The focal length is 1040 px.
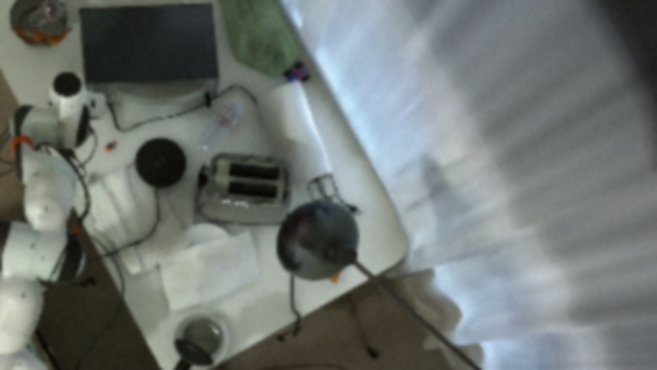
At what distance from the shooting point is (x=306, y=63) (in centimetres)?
304.6

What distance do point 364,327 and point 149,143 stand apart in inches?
46.66

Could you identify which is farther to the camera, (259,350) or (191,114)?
(259,350)

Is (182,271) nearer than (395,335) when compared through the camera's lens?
Yes

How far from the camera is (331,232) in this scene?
2322 mm

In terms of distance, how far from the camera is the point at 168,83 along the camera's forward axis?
278.6 cm

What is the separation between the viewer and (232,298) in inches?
113.19

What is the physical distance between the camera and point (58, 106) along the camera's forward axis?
8.173ft

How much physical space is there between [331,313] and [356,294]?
0.368 ft

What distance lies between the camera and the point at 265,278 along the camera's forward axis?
290.3cm

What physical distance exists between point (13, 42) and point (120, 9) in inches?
14.39

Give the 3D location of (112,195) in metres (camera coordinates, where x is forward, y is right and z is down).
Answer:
(2.842, -0.594, 0.028)

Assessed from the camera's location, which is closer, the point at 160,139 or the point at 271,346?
the point at 160,139

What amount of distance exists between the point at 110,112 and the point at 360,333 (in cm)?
128.5

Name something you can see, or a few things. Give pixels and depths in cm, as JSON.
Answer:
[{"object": "white cylinder", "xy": [290, 125], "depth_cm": 289.2}, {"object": "white sheet", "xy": [230, 265], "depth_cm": 287.1}, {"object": "black lamp", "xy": [317, 251], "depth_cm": 231.9}, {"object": "silver toaster", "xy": [222, 193], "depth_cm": 273.8}, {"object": "glass kettle", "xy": [209, 344], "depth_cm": 281.4}]

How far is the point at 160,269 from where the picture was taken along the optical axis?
283.3cm

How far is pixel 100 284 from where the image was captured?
3543 mm

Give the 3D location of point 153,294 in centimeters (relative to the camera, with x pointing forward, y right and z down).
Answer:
(283.7, -47.9, 30.1)
